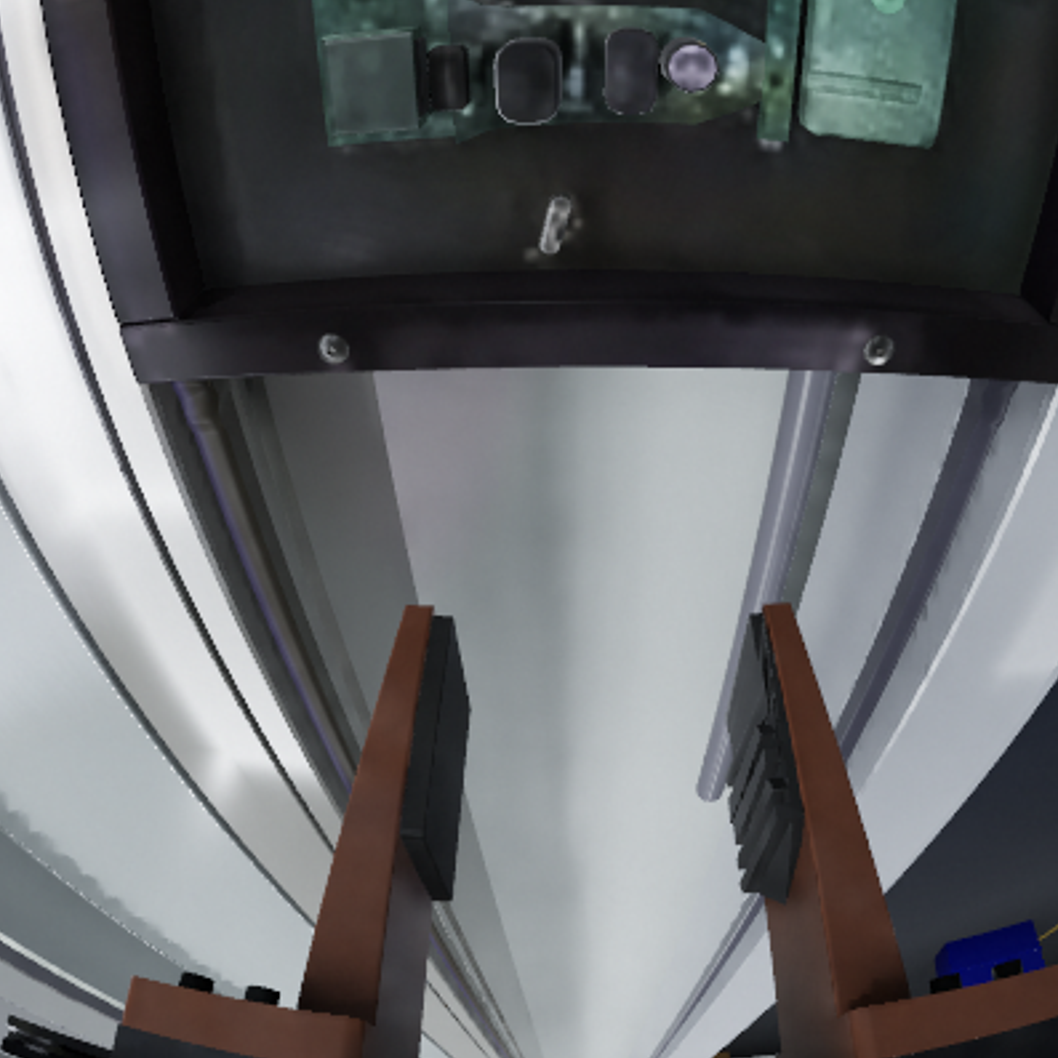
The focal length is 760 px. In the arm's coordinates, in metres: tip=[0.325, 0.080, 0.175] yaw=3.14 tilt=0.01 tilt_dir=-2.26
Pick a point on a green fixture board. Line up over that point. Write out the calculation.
Green fixture board: pixel (395, 33)
Spot straight below the gripper: (584, 265)
Gap right in the image ≈ -0.028 m
Gap up in the image ≈ 0.088 m
Image right, in the arm's axes = (cos(yaw), sin(yaw)) = (cos(3.14), sin(3.14)) = (-1.000, 0.002)
Image up, in the arm's axes = (-sin(yaw), cos(yaw)) = (-0.002, -1.000)
Move = gap right × image right + gap up × image up = -0.028 × (-1.000, 0.002) + 0.088 × (-0.002, -1.000) = (0.028, -0.088) m
Goal = tip + move = (0.325, 0.080) + (0.028, -0.088) = (0.353, -0.008) m
Distance to move = √(0.028² + (-0.088)²) = 0.092 m
Lined up before moving (within 0.02 m)? 0.092 ≥ 0.02, so no
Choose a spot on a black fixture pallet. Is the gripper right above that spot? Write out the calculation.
Black fixture pallet: pixel (736, 254)
Spot straight below the gripper: (584, 265)
Gap right in the image ≈ 0.023 m
Gap up in the image ≈ 0.050 m
Image right, in the arm's axes = (cos(yaw), sin(yaw)) = (cos(3.14), sin(3.14)) = (-1.000, 0.002)
Image up, in the arm's axes = (-sin(yaw), cos(yaw)) = (-0.002, -1.000)
Move = gap right × image right + gap up × image up = 0.023 × (-1.000, 0.002) + 0.050 × (-0.002, -1.000) = (-0.023, -0.050) m
Goal = tip + move = (0.325, 0.080) + (-0.023, -0.050) = (0.302, 0.030) m
Distance to move = √((-0.023)² + (-0.050)²) = 0.055 m
Lined up (within 0.02 m)? 0.055 ≥ 0.02, so no
